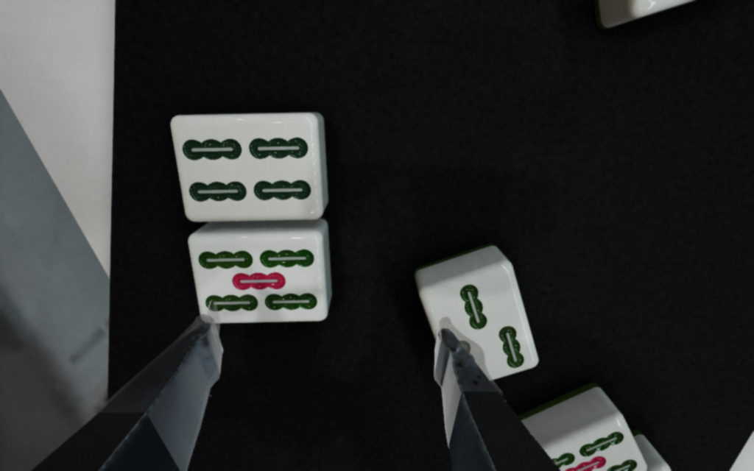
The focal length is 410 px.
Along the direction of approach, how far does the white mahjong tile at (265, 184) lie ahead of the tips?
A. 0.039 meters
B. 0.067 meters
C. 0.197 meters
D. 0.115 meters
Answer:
A.
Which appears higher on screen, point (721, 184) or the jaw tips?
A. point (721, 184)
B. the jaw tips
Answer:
A.
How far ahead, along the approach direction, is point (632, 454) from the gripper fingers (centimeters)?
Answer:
1.1 centimeters
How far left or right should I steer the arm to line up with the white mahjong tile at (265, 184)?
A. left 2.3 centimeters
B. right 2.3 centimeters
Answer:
A.
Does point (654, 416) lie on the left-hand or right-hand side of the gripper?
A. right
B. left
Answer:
A.
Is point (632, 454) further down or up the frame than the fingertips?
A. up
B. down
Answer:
B.
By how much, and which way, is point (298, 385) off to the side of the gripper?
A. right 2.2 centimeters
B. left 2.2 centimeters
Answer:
B.
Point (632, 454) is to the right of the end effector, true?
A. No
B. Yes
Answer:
B.
